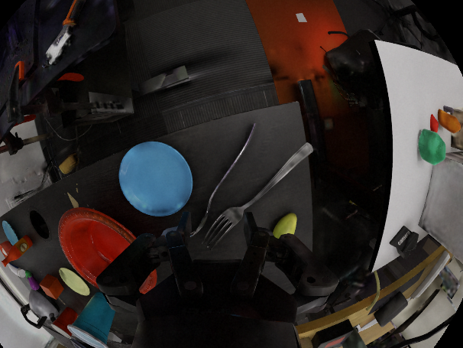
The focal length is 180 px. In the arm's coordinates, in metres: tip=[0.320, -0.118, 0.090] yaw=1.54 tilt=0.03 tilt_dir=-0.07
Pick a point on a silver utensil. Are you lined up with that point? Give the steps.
Silver utensil: at (250, 136)
Where the gripper would land: (217, 196)
Offset right in the picture ≈ 0.036 m
Offset up in the picture ≈ 0.077 m
Picture right, in the arm's axes = (cos(yaw), sin(yaw)) = (cos(1.54), sin(1.54)) = (0.031, 1.000)
Picture up, in the arm's axes = (-sin(yaw), cos(yaw)) = (-1.000, 0.031)
Move = offset right × picture right + offset up × picture up = 0.036 × (0.031, 1.000) + 0.077 × (-1.000, 0.031) = (-0.076, 0.038) m
Target = tip + move = (0.320, -0.118) + (-0.076, 0.038) = (0.244, -0.080) m
Length of the move = √((-0.076)² + 0.038²) = 0.085 m
Lined up (within 0.02 m)? 0.085 ≥ 0.02, so no
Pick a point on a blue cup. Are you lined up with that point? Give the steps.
Blue cup: at (98, 311)
Where the gripper would land: (217, 196)
Offset right in the picture ≈ -0.257 m
Offset up in the picture ≈ -0.250 m
Picture right, in the arm's axes = (cos(yaw), sin(yaw)) = (cos(1.54), sin(1.54)) = (0.031, 1.000)
Picture up, in the arm's axes = (-sin(yaw), cos(yaw)) = (-1.000, 0.031)
Move = offset right × picture right + offset up × picture up = -0.257 × (0.031, 1.000) + (-0.250) × (-1.000, 0.031) = (0.242, -0.265) m
Target = tip + move = (0.320, -0.118) + (0.242, -0.265) = (0.562, -0.383) m
Length of the move = √(0.242² + (-0.265)²) = 0.359 m
Lined up (within 0.02 m)? 0.359 ≥ 0.02, so no
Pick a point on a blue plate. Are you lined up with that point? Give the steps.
Blue plate: at (151, 164)
Where the gripper would land: (217, 196)
Offset right in the picture ≈ -0.081 m
Offset up in the picture ≈ 0.045 m
Picture right, in the arm's axes = (cos(yaw), sin(yaw)) = (cos(1.54), sin(1.54)) = (0.031, 1.000)
Picture up, in the arm's axes = (-sin(yaw), cos(yaw)) = (-1.000, 0.031)
Move = offset right × picture right + offset up × picture up = -0.081 × (0.031, 1.000) + 0.045 × (-1.000, 0.031) = (-0.048, -0.080) m
Target = tip + move = (0.320, -0.118) + (-0.048, -0.080) = (0.272, -0.198) m
Length of the move = √((-0.048)² + (-0.080)²) = 0.093 m
Lined up (within 0.02 m)? 0.093 ≥ 0.02, so no
